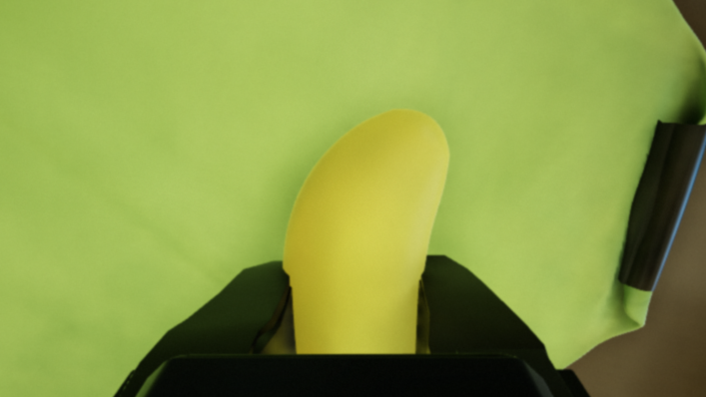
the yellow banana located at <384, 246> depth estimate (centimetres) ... 7.8
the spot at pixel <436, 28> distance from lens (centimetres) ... 10.9
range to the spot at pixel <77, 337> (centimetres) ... 14.1
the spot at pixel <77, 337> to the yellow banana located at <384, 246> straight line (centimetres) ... 12.4
